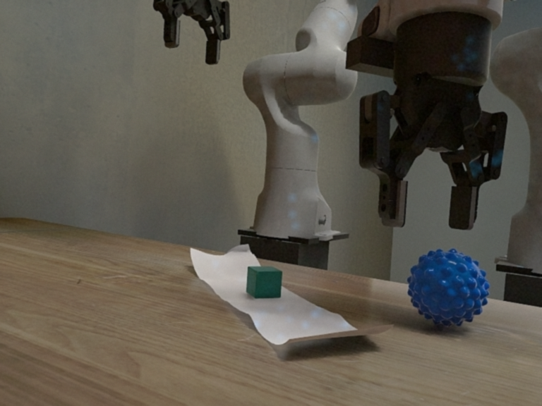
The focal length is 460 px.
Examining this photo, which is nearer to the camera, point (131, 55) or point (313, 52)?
point (313, 52)

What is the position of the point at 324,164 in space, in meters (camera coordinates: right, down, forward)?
(0.258, -0.186, 2.241)

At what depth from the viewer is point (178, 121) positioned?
4.600 feet

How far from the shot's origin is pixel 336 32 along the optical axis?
100.5 centimetres

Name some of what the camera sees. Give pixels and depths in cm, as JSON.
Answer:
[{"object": "blue spiky ball", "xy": [440, 275], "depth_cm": 36.5}, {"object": "small green cube", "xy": [259, 288], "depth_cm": 42.6}, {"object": "white paper strip", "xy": [224, 280], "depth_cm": 50.2}]

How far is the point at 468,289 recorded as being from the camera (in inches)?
14.10

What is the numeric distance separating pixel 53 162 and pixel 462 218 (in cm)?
95.9

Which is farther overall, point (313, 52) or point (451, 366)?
point (313, 52)

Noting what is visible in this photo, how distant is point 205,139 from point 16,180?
2.053 feet

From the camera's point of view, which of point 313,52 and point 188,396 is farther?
point 313,52

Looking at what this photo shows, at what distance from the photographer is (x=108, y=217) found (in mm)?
1212

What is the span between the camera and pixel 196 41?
144.6 cm

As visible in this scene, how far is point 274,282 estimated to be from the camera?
1.414ft

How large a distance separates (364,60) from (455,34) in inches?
3.51

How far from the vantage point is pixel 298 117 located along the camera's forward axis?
100.6 cm

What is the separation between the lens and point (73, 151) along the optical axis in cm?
111.5

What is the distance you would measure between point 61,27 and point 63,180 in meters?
0.35

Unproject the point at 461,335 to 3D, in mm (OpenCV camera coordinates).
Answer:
(149, 104, 363)
